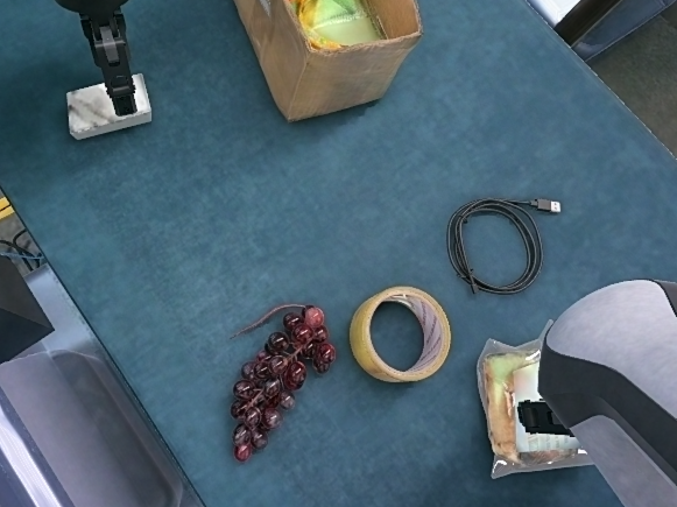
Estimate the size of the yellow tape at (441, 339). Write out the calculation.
Actual size ≈ 10.1 cm
Opposite edges: (349, 333), (449, 333)
Size in the image = 449 − 349 = 100 px
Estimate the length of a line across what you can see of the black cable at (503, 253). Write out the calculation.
Actual size ≈ 11.2 cm
Opposite edges: (503, 199), (503, 294)
Size in the image = 294 − 199 = 95 px
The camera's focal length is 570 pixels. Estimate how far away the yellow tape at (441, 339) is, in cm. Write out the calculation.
Distance from the camera = focal length × actual size / size in the image = 570 × 10.1 / 100 = 57.6 cm
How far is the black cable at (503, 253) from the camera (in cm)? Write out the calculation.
Distance from the camera = focal length × actual size / size in the image = 570 × 11.2 / 95 = 67.2 cm
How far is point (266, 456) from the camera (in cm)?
55.4
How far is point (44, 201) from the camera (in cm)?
60.4
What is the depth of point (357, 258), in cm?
63.9
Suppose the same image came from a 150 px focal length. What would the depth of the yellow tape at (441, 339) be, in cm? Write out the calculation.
Distance from the camera = focal length × actual size / size in the image = 150 × 10.1 / 100 = 15.2 cm
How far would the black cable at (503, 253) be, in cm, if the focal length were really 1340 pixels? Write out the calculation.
Distance from the camera = focal length × actual size / size in the image = 1340 × 11.2 / 95 = 158.0 cm
